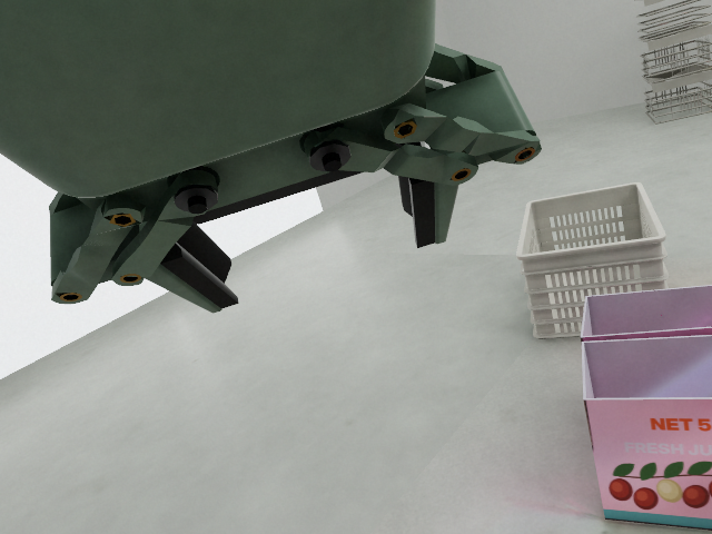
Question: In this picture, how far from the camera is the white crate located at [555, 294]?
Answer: 1435 mm

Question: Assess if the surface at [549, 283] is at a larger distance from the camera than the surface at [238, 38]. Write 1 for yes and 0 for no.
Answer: 1

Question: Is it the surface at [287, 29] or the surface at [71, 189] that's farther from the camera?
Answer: The surface at [71, 189]

